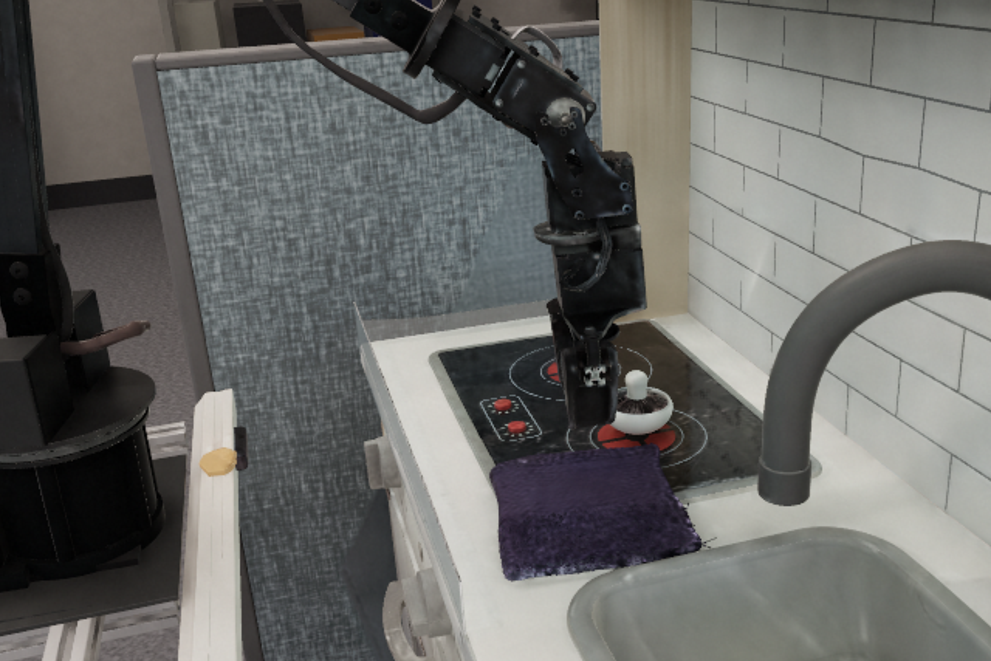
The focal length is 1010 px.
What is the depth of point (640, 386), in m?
0.649
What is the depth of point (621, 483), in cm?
58.6
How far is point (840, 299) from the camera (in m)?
0.410
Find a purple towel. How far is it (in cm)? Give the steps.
Pixel: (620, 503)
Opposite edges: (498, 520), (677, 497)
Size in the image = √((677 − 498)² + (520 − 497)²) = 180 px
True size ≈ 10.2 cm
Distance from the camera = focal length × true size ÷ size in the image = 1010 × 10.2 ÷ 180 = 57.2 cm
